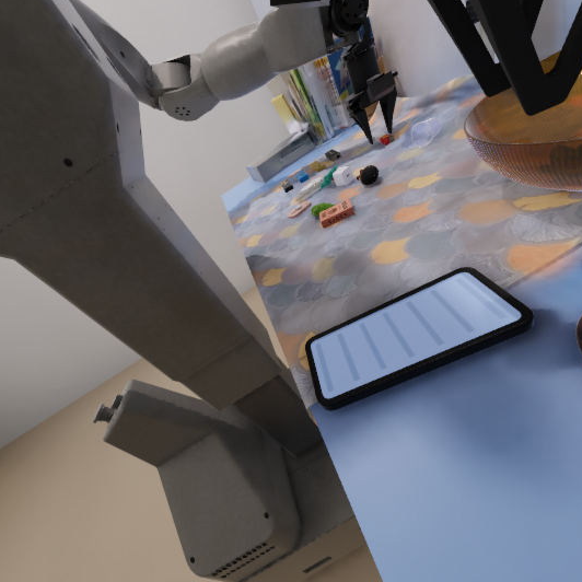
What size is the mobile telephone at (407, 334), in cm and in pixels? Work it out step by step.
Real span ≈ 16.6 cm
Edges: (310, 374), (509, 293)
Span in the image = √((509 − 310)² + (374 − 293)²) = 215 px
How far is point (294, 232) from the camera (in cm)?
50.9
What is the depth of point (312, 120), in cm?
88.0
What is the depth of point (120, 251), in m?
0.350
